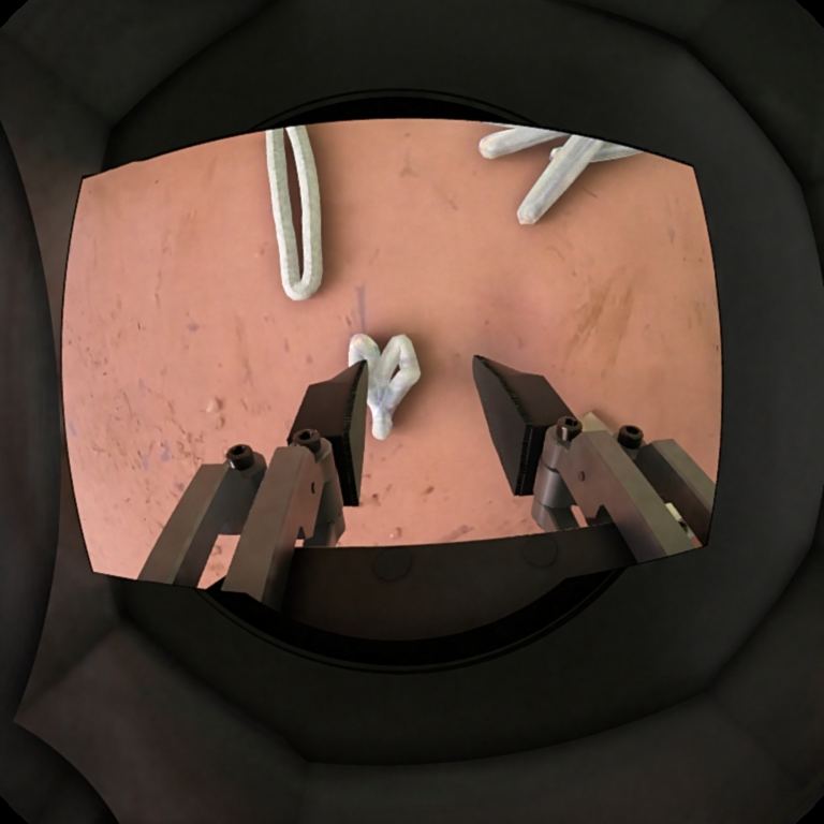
Query: How far does the arm still need to advance before the fingertips are even with the white fuzzy stem at column 572, row 153, in centimeters?
Result: 3.0 centimetres forward.
Query: Could you estimate how far the surface at column 505, row 141 is from the camera, in centimeters?
Result: That's 12.3 centimetres.
Query: Say the depth of the surface at column 308, row 248. (Unit: centimeters)
Result: Somewhere near 13.7 centimetres.
Query: The surface at column 602, row 149 — how far ahead of the fingertips along the approach axis, in centimeters?
Result: About 3.8 centimetres.
